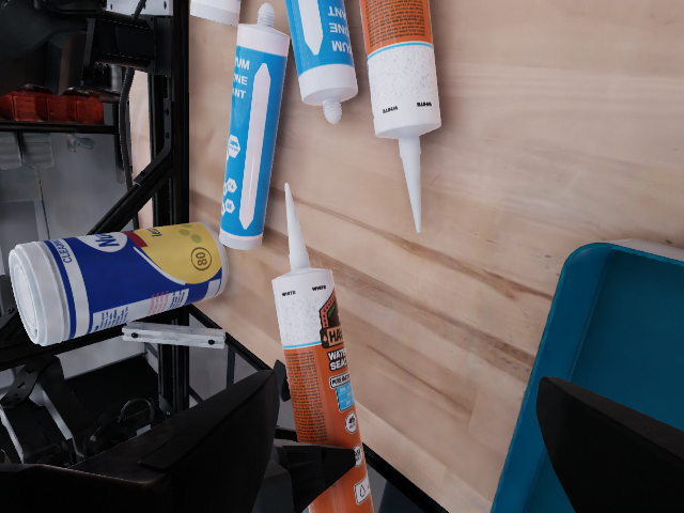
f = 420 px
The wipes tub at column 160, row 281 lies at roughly 48.8 cm from the camera.
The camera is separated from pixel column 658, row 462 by 6.3 cm.
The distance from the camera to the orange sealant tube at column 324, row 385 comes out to 30.0 cm.
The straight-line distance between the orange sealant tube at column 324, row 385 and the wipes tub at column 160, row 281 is 28.0 cm.
